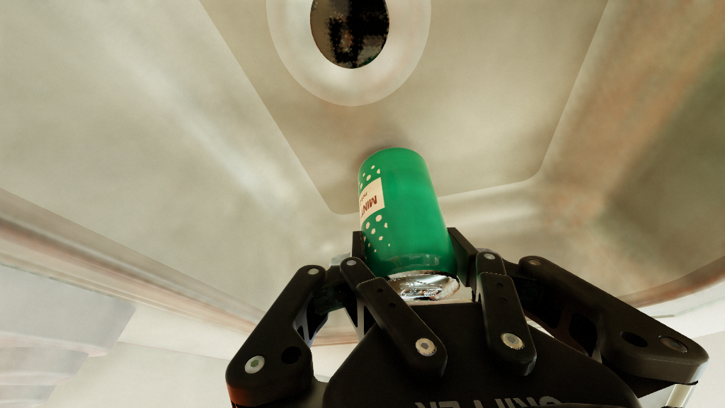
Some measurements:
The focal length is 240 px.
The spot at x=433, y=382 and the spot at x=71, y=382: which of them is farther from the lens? the spot at x=71, y=382
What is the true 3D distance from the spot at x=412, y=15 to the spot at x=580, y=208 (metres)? 0.23 meters
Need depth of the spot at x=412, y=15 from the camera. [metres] 0.13 meters
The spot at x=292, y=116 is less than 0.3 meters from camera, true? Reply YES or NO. YES
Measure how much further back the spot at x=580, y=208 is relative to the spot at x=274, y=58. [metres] 0.08 meters
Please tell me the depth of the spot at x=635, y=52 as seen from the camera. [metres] 0.14 meters
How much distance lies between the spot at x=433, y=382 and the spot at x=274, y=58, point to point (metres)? 0.17 meters
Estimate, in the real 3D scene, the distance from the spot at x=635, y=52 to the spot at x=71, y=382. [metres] 0.46 meters
